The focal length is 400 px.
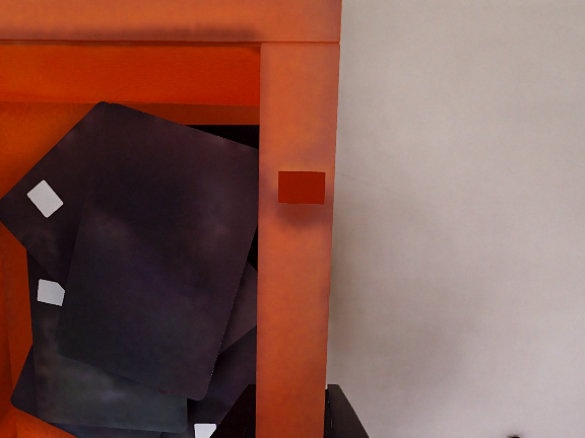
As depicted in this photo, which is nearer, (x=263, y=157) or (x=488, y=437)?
(x=263, y=157)

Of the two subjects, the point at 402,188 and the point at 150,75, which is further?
the point at 402,188

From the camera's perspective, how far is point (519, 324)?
160 millimetres

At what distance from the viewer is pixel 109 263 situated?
0.415 ft

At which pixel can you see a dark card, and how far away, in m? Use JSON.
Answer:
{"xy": [24, 393], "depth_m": 0.143}

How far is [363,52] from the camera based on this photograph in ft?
0.47

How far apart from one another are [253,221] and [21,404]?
11.0cm

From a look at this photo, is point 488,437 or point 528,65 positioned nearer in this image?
point 528,65

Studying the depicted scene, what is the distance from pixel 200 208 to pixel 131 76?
48mm

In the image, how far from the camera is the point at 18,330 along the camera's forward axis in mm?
145

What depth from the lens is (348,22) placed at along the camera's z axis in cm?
14.2

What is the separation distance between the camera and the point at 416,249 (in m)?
0.16

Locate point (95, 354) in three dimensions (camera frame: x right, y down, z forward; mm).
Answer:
(-65, 45, 132)

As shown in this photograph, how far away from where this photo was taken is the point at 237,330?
129mm

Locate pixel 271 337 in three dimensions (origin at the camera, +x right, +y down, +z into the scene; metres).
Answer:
(-0.003, 0.018, 0.061)

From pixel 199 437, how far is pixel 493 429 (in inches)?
4.76

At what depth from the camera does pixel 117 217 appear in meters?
0.12

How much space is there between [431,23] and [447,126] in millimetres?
36
